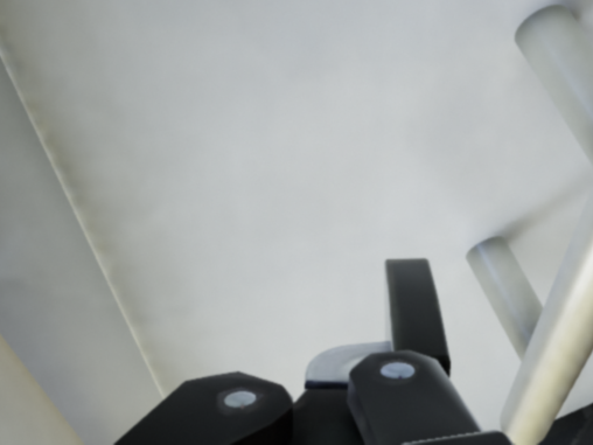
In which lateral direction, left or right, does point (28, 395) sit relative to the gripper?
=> Left.
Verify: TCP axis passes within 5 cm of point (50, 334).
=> No.
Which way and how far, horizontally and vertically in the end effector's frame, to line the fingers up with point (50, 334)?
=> Left by 9.4 cm; down by 2.4 cm.
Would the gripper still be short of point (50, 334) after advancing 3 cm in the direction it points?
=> Yes.
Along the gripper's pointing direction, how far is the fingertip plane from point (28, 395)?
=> Approximately 4.1 cm.
